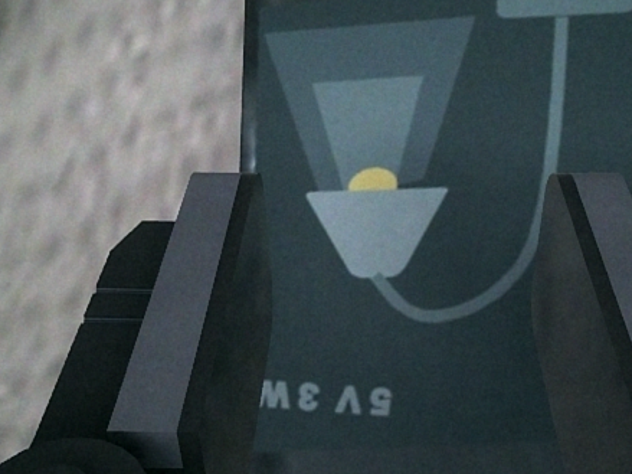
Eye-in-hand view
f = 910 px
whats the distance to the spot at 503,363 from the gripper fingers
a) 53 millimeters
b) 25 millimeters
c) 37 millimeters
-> a) 53 millimeters
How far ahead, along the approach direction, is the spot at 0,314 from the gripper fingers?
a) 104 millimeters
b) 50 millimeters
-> a) 104 millimeters
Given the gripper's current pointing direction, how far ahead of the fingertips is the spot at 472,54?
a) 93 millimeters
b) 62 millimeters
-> b) 62 millimeters
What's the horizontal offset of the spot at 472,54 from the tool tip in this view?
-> 13 millimeters to the right
